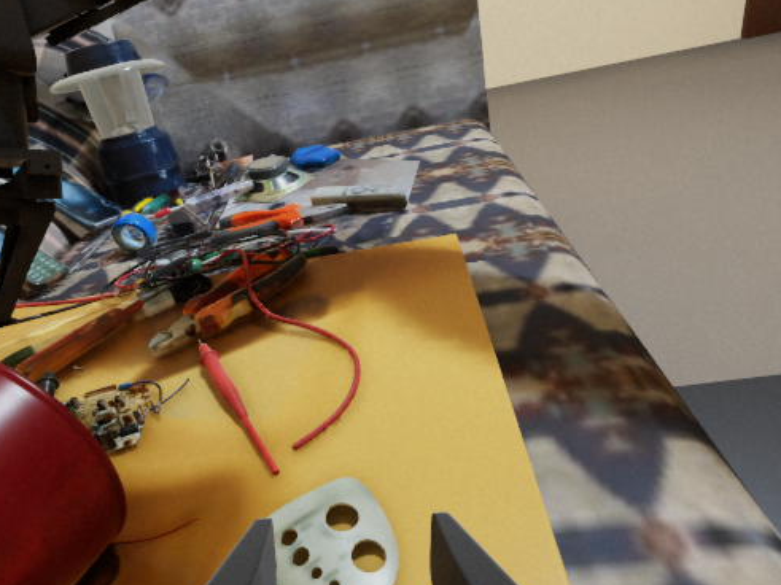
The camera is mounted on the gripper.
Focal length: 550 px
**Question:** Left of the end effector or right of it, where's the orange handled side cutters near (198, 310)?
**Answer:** Left, that's it.

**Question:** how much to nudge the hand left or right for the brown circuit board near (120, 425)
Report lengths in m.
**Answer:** 0.132 meters left, more or less.

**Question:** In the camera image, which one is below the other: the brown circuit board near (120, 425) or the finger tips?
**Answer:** In the camera image, the finger tips are below the brown circuit board near (120, 425).

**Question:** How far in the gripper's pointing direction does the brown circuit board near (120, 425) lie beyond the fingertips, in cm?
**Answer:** Roughly 20.8 centimeters ahead of the tips.

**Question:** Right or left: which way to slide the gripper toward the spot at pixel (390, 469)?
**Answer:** That's right.

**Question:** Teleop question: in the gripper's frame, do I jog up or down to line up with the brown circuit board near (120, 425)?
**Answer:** Shift down.

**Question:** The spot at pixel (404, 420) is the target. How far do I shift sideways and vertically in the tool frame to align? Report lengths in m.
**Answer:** You'd move 0.037 meters right and 0.095 meters down.

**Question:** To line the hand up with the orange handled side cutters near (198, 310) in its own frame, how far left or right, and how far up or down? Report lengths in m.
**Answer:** Shift 0.108 meters left and 0.090 meters down.

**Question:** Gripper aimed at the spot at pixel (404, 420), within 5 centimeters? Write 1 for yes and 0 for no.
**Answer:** 0

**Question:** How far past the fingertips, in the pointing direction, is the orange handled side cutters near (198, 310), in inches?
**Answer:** 12.9 inches.

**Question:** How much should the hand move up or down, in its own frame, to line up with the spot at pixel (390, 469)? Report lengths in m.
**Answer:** Shift 0.102 meters down.

